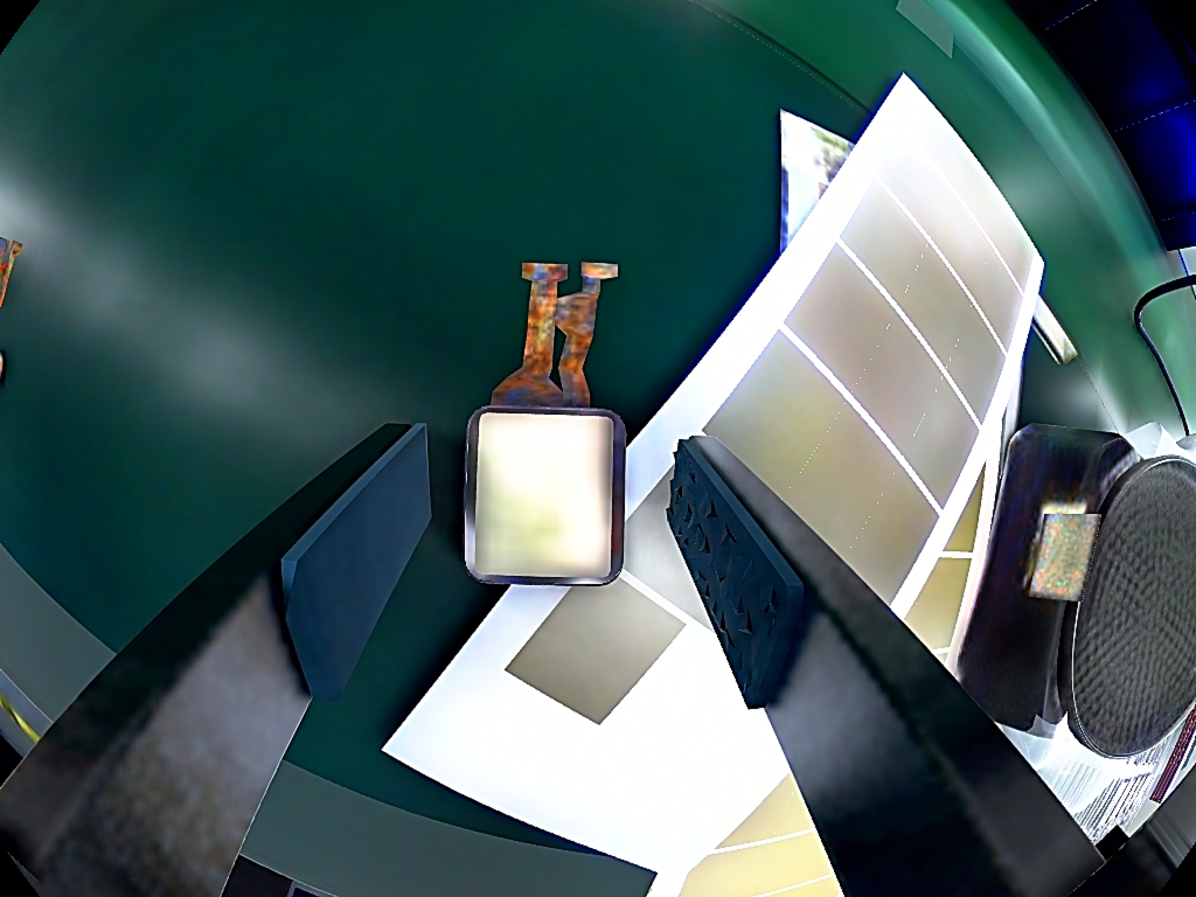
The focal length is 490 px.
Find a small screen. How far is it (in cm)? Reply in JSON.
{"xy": [540, 454], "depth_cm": 10.3}
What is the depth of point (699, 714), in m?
0.113
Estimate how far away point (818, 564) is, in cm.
4.9
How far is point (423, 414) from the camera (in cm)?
10.3
